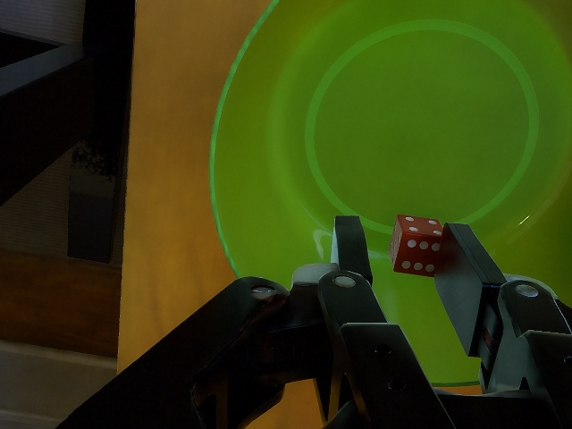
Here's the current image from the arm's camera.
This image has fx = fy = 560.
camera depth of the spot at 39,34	90.8 centimetres.
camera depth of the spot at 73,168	85.5 centimetres.
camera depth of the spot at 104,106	79.2 centimetres.
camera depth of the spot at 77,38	90.8 centimetres.
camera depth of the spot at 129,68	79.6 centimetres.
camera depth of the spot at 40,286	111.0 centimetres.
